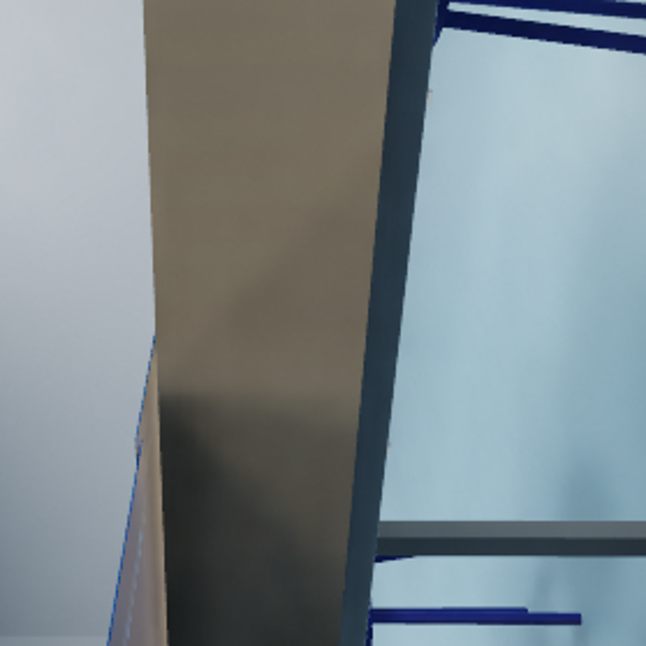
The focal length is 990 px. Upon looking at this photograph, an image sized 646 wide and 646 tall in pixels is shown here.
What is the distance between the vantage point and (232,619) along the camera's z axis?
140 mm

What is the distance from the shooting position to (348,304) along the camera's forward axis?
0.382 ft

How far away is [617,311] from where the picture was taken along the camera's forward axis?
1.90 m

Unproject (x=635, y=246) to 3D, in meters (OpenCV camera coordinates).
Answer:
(0.546, -0.134, 1.824)

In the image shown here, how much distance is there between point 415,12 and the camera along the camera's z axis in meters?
0.27

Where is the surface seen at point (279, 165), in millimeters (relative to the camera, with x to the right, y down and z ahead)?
(-5, -17, 107)

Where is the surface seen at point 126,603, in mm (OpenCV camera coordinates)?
(-20, 28, 95)

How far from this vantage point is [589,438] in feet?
6.67

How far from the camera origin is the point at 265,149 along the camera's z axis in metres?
0.11

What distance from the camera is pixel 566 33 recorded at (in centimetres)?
146.4

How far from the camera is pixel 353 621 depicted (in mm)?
391

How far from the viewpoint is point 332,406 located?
12.3 centimetres
